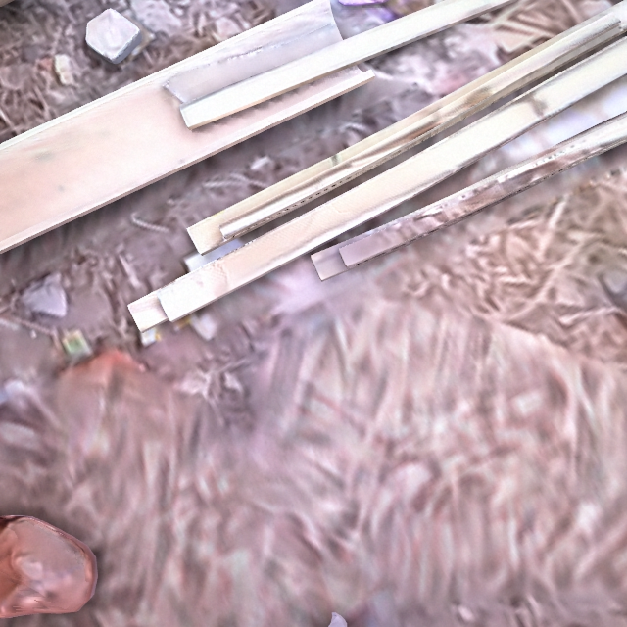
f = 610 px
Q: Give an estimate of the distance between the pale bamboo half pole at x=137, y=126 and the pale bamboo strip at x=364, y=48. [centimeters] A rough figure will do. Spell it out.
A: Eighteen centimetres
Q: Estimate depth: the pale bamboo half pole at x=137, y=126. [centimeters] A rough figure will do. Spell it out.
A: Forty-five centimetres
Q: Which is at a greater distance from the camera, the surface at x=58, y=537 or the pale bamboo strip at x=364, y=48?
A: The pale bamboo strip at x=364, y=48
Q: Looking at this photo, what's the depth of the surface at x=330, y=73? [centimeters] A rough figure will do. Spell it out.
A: Forty-five centimetres
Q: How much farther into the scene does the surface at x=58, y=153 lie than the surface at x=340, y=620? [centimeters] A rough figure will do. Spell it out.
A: Eight centimetres
